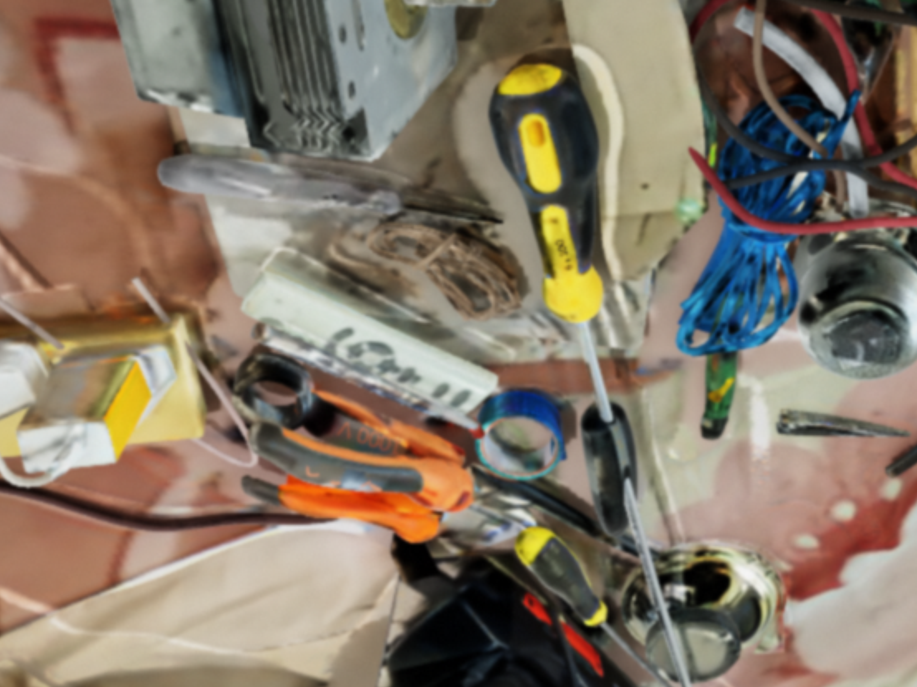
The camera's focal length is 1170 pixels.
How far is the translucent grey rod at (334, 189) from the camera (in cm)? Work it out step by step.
Actual size: about 12.2 cm
Edge pixels: (157, 169), (440, 202)
Size in the image = sqrt((440 - 157)^2 + (202 - 169)^2) = 285 px
Distance from the camera = focal length * actual size / size in the image = 1170 * 12.2 / 285 = 50.1 cm
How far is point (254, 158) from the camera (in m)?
0.522
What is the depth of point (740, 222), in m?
0.540
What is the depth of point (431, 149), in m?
0.524
